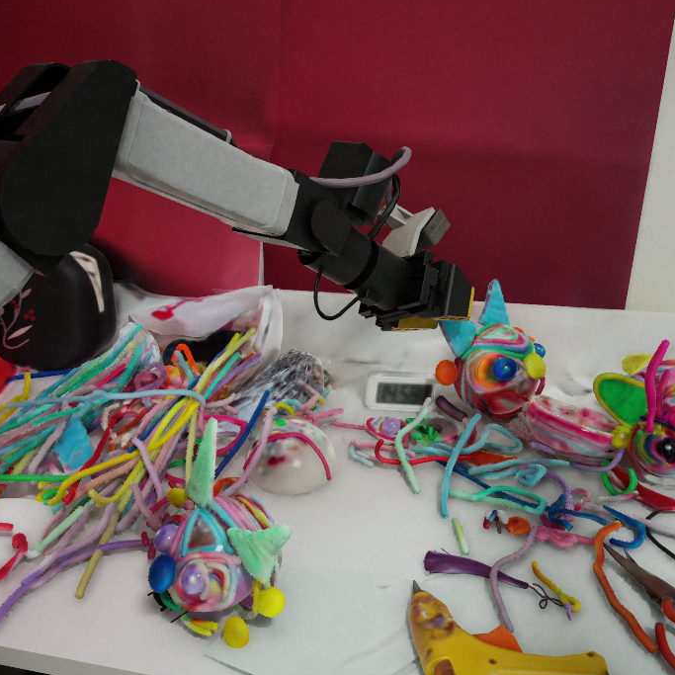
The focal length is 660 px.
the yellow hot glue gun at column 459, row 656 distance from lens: 16 inches.
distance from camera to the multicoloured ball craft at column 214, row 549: 18 inches.
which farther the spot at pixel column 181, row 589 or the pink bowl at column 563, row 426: The pink bowl at column 563, row 426.
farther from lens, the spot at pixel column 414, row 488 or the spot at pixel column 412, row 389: The spot at pixel column 412, row 389.
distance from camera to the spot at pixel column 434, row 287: 27 inches.
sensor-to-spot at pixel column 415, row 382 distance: 31 inches.
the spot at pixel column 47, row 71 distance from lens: 17 inches.
